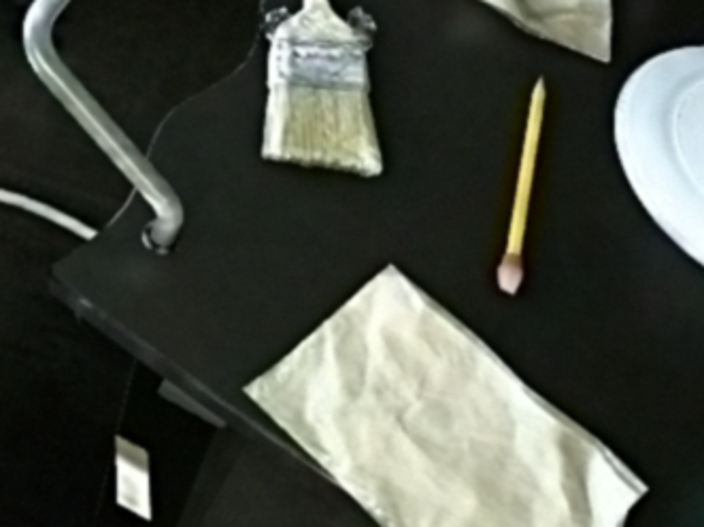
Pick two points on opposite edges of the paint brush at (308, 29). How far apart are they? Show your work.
Actual size ≈ 6.3 cm
Edge pixels: (264, 29), (376, 31)
Apparent size = √((376 - 264)² + (31 - 29)²) = 112 px
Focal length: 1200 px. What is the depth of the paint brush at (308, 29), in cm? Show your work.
Distance = focal length × actual size / apparent size = 1200 × 6.3 / 112 = 67.5 cm
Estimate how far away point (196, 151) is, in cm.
61.3
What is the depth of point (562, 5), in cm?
74.3
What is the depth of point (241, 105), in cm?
63.9
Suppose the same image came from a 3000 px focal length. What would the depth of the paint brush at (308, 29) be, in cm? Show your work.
Distance = focal length × actual size / apparent size = 3000 × 6.3 / 112 = 168.8 cm
